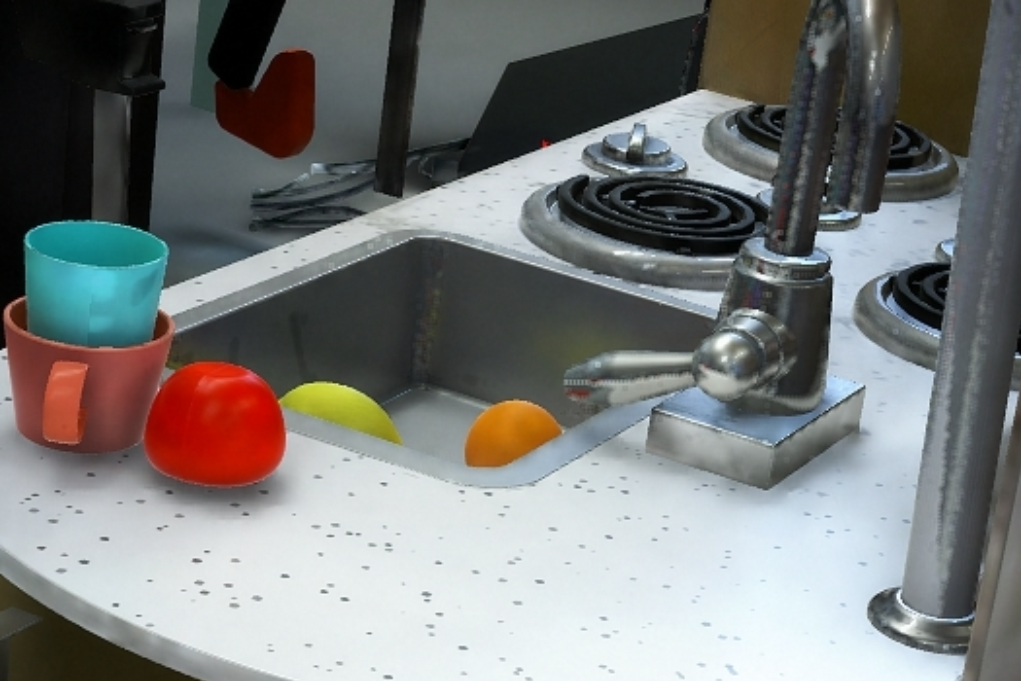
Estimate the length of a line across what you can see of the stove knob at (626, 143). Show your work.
Real span ≈ 3.5 cm
Opposite edges: (601, 143), (668, 143)
Apparent span = 668 - 601 = 67 px
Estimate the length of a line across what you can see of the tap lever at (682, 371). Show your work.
Real span ≈ 7.7 cm
Opposite edges: (577, 400), (777, 346)
Apparent span = √((777 - 577)² + (400 - 346)²) = 207 px
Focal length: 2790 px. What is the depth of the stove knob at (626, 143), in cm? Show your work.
Depth = focal length × real span / apparent span = 2790 × 3.5 / 67 = 145.7 cm
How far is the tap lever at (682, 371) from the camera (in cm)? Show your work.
Depth = focal length × real span / apparent span = 2790 × 7.7 / 207 = 103.8 cm
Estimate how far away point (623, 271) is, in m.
1.22
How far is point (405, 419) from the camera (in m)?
1.21
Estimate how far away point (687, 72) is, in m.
1.62
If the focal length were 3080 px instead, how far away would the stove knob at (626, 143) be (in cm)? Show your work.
Depth = focal length × real span / apparent span = 3080 × 3.5 / 67 = 160.9 cm
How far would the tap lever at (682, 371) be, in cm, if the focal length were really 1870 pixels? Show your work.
Depth = focal length × real span / apparent span = 1870 × 7.7 / 207 = 69.6 cm
